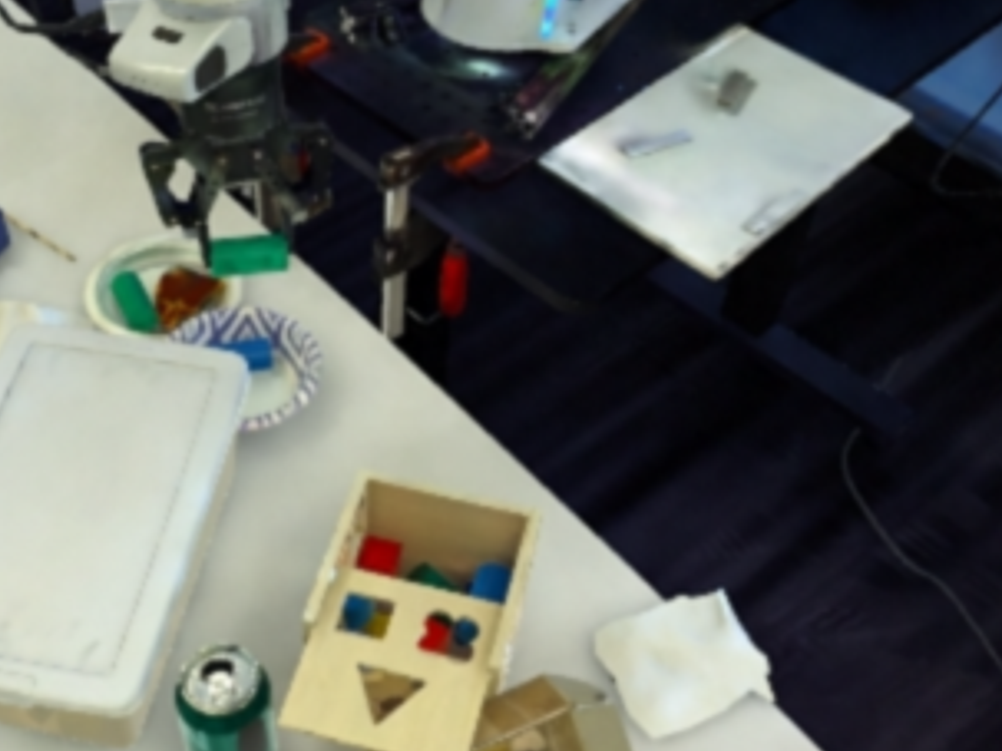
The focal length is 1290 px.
The physical width of the white napkin at [672, 656] comes out to 11 cm.
The z-distance from the camera to the white napkin at [672, 656] is 100 cm.
